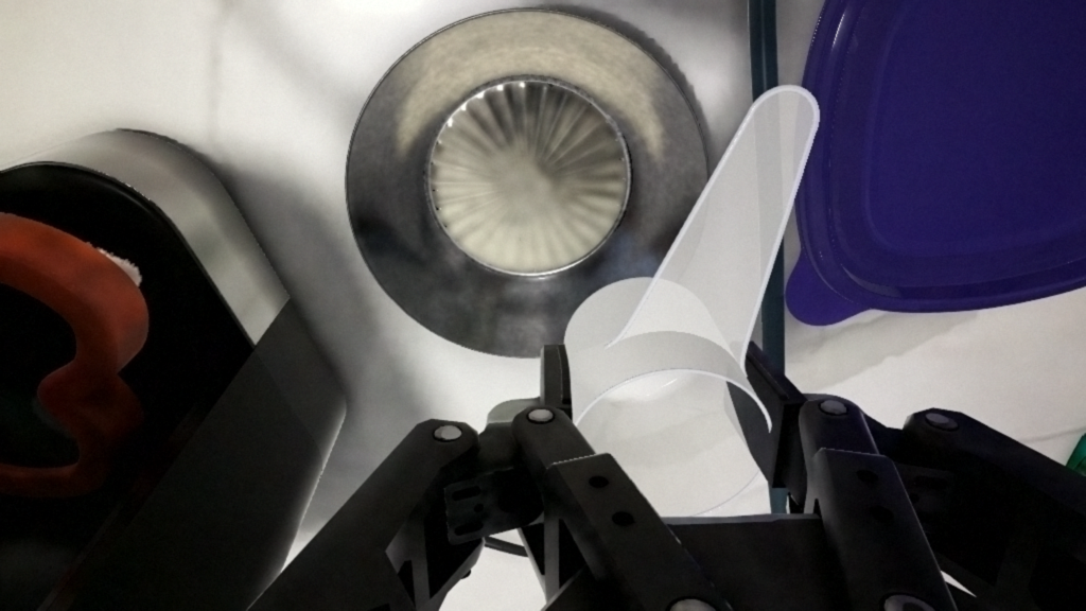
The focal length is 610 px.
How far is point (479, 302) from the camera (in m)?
0.26
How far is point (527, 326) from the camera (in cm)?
26.2
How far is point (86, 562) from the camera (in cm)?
15.3
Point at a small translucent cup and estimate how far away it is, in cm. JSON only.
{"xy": [694, 325], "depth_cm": 14.3}
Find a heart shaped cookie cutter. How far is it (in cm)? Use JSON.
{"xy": [85, 265], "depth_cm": 18.0}
